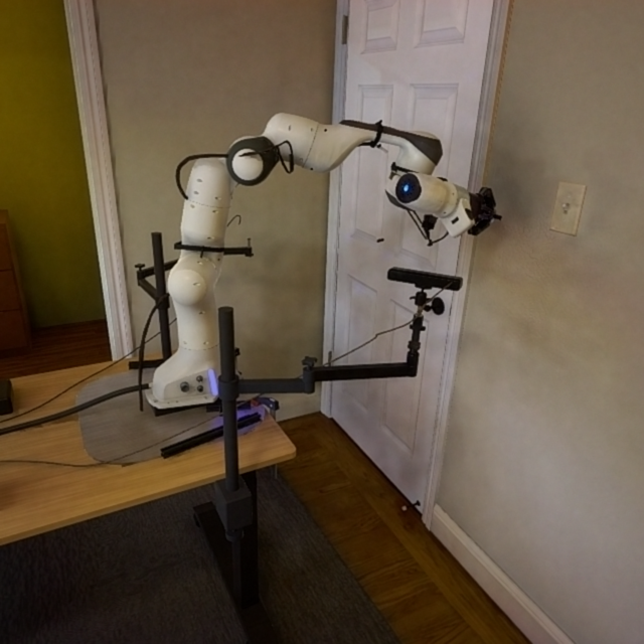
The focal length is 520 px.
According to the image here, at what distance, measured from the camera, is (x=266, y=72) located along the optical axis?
2082mm

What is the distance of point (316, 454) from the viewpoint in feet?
8.21

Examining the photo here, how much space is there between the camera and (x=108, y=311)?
216.3 centimetres

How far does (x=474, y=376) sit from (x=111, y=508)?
115.9cm

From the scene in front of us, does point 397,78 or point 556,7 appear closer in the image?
point 556,7

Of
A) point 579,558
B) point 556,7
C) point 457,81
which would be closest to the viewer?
point 556,7

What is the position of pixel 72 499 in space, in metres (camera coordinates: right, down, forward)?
(-0.528, 0.376, 1.102)

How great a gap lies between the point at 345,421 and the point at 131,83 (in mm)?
1761

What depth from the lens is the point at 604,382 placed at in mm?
1304

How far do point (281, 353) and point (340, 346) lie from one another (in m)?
0.30

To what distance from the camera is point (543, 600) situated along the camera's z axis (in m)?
1.60

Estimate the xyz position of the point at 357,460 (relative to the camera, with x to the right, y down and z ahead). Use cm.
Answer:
(17.0, 65.7, 247.0)

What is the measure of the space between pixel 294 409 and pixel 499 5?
199.9 cm

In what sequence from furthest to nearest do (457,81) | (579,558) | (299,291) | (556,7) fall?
1. (299,291)
2. (457,81)
3. (579,558)
4. (556,7)

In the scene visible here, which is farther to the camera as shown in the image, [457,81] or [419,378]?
[419,378]

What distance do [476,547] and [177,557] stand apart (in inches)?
42.44

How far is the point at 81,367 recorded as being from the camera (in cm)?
163.2

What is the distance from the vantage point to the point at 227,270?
7.580 ft

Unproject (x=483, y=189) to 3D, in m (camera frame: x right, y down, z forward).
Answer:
(0.419, -0.344, 1.351)

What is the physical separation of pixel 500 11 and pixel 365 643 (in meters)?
1.88

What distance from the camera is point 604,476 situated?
4.411ft

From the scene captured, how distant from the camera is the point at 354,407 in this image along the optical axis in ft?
8.29
